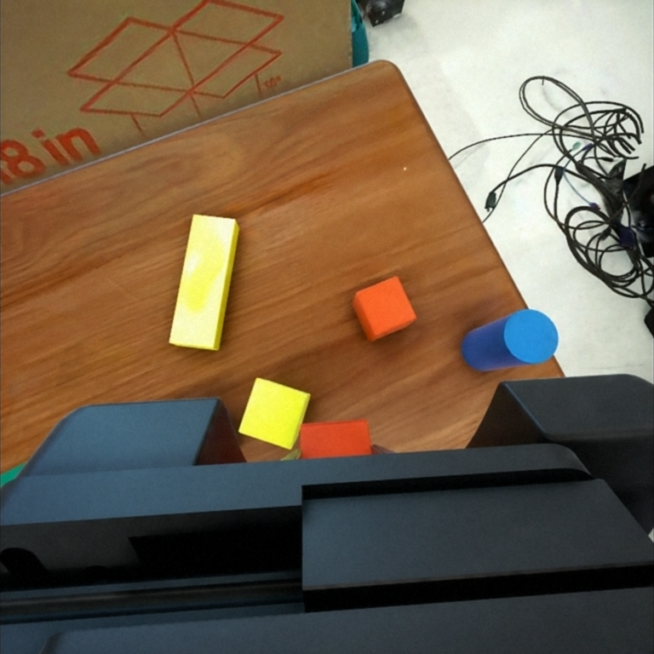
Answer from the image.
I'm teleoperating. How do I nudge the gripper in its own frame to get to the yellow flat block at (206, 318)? left by 3.0 inches, up by 0.1 inches, forward by 4.4 inches
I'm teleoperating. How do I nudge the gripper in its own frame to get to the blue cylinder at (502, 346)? right by 3.8 inches, up by 0.5 inches, forward by 2.3 inches
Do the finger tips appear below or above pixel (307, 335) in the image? below
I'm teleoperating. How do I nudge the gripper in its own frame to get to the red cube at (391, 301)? right by 1.7 inches, up by 0.7 inches, forward by 4.0 inches
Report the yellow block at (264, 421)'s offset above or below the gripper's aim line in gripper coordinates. down by 0.5 inches
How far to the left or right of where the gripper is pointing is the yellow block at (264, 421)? left by 1.3 inches
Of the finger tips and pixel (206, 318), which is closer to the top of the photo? pixel (206, 318)
